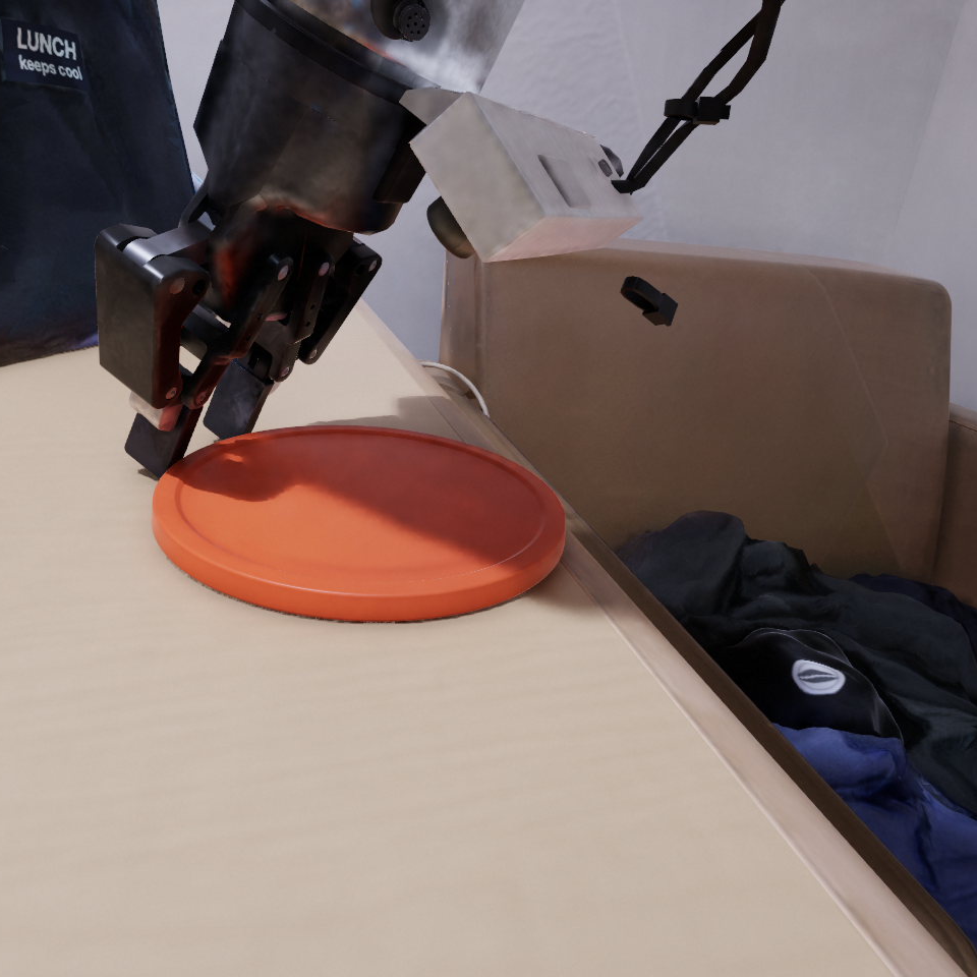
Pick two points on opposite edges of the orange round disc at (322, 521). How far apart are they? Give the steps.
True span ≈ 14.8 cm
Endpoints: (151, 512), (565, 534)
Apparent span = √((565 − 151)² + (534 − 512)²) = 415 px
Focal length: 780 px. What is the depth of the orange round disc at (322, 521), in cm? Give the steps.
Depth = focal length × true span / apparent span = 780 × 14.8 / 415 = 27.8 cm
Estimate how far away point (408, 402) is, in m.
0.455
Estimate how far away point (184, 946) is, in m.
0.139
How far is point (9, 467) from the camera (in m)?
0.316
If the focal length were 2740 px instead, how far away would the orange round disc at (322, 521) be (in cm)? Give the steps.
Depth = focal length × true span / apparent span = 2740 × 14.8 / 415 = 97.7 cm
